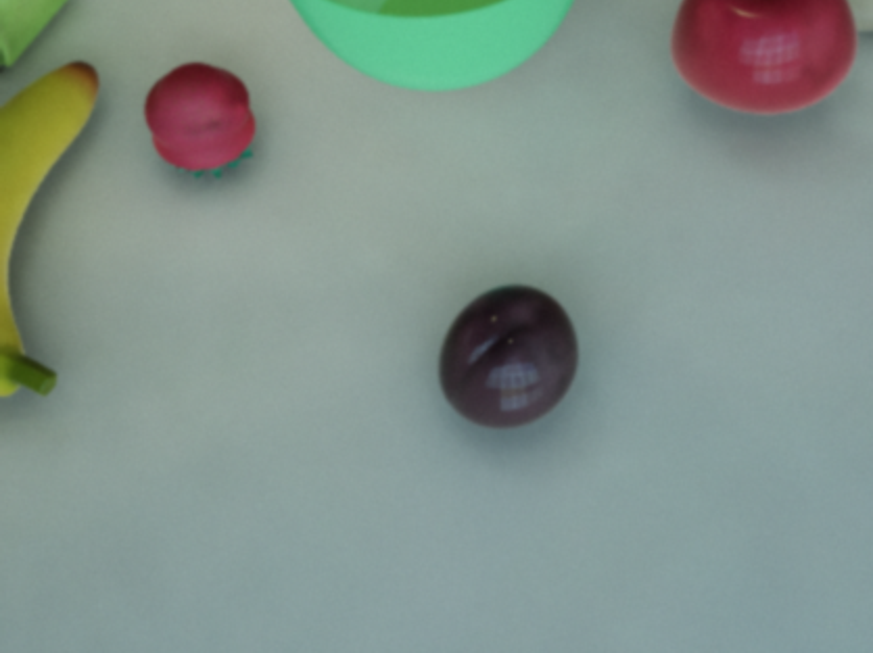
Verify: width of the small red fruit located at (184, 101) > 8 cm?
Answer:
no
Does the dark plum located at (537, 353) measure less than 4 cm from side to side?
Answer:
no
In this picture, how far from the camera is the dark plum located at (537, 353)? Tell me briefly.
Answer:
The dark plum located at (537, 353) is at a depth of 95.5 cm.
